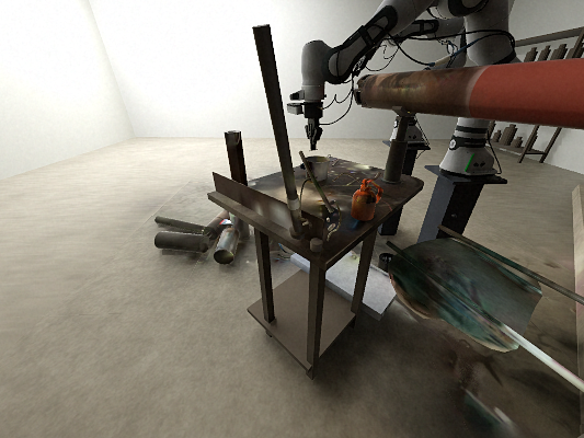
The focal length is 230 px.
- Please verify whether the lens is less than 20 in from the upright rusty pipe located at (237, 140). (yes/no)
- No.
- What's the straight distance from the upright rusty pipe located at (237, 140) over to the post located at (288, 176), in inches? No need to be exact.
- Roughly 15 in.
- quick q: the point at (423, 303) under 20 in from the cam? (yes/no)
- No.
